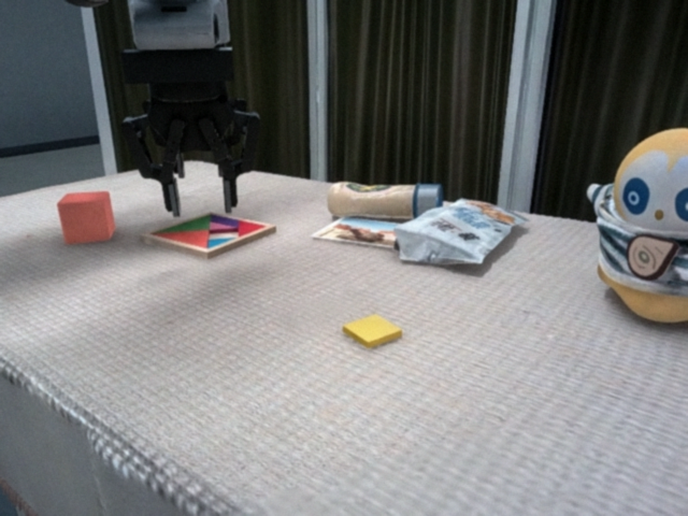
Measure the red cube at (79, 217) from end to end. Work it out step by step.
Physical size ≈ 6.3 cm
Endpoints: (60, 219), (112, 214)
Size in pixels = √((112 - 60)² + (219 - 214)²) = 52 px
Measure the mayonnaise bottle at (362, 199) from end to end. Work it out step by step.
Physical size ≈ 11.7 cm
Endpoints: (327, 199), (412, 200)
Size in pixels = √((412 - 327)² + (200 - 199)²) = 85 px
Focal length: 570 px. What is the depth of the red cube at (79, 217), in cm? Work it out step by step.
Distance = focal length · physical size / size in pixels = 570 · 6.3 / 52 = 69.1 cm
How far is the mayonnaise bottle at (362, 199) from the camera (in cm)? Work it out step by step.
Distance = focal length · physical size / size in pixels = 570 · 11.7 / 85 = 78.5 cm
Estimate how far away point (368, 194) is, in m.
0.763
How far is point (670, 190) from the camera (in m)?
0.445
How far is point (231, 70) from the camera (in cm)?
48.5
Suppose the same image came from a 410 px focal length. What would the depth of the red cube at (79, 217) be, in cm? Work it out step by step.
Distance = focal length · physical size / size in pixels = 410 · 6.3 / 52 = 49.7 cm
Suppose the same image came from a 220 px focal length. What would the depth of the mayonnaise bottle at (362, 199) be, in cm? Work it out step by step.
Distance = focal length · physical size / size in pixels = 220 · 11.7 / 85 = 30.3 cm
